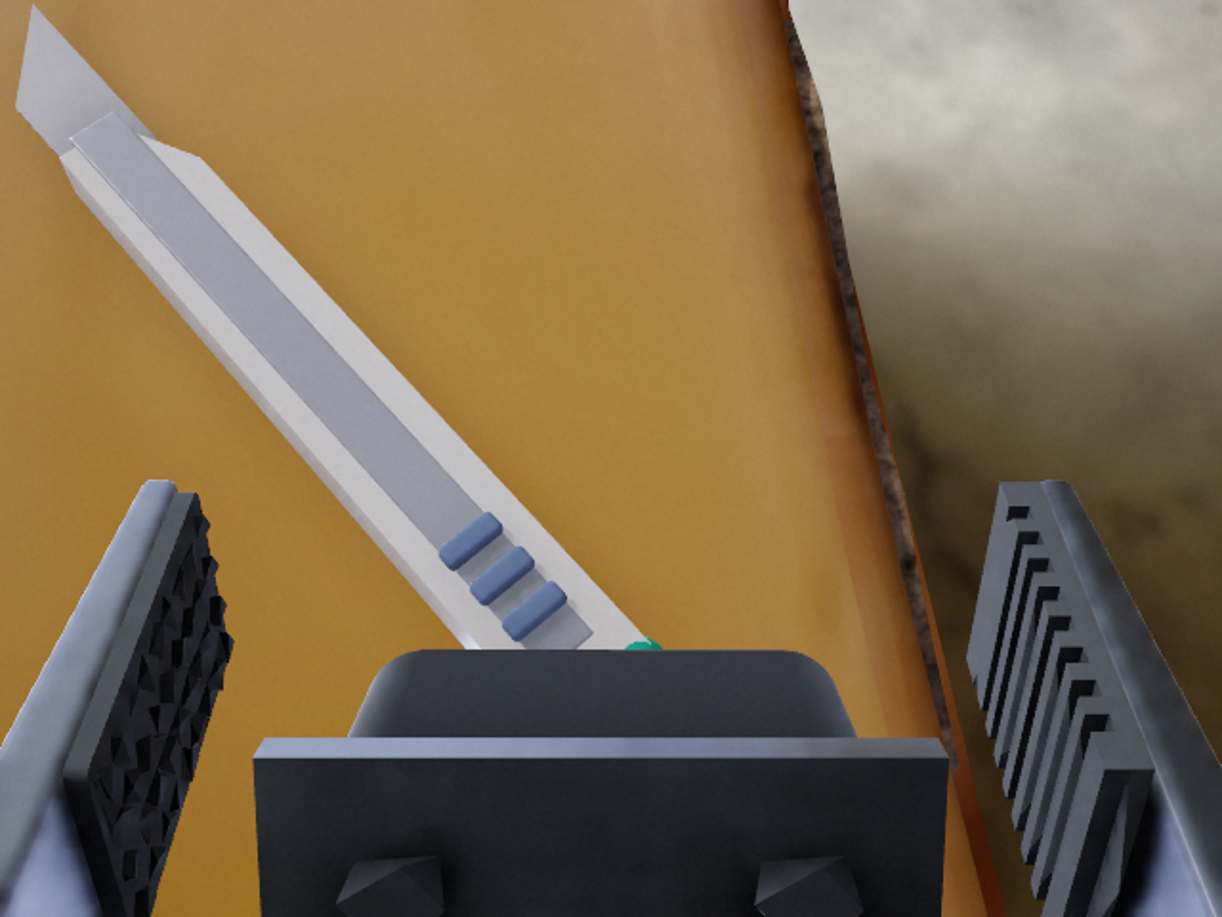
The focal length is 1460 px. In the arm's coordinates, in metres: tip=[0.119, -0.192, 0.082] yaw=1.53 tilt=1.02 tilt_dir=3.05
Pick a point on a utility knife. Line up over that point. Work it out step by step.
Utility knife: at (338, 423)
Spot straight below the gripper: (577, 698)
Error right in the picture: about -0.036 m
Error up in the picture: about 0.041 m
Picture right, in the arm's axes = (cos(yaw), sin(yaw)) = (cos(1.53), sin(1.53)) = (0.041, 0.999)
Picture up, in the arm's axes = (-sin(yaw), cos(yaw)) = (-0.999, 0.041)
Move = error right * picture right + error up * picture up = -0.036 * (0.041, 0.999) + 0.041 * (-0.999, 0.041) = (-0.042, -0.034) m
New position = tip + move = (0.119, -0.192) + (-0.042, -0.034) = (0.077, -0.226) m
Distance to move = sqrt((-0.042)^2 + (-0.034)^2) = 0.054 m
Lined up before the move (within 0.02 m)? 0.054 >= 0.02, so no
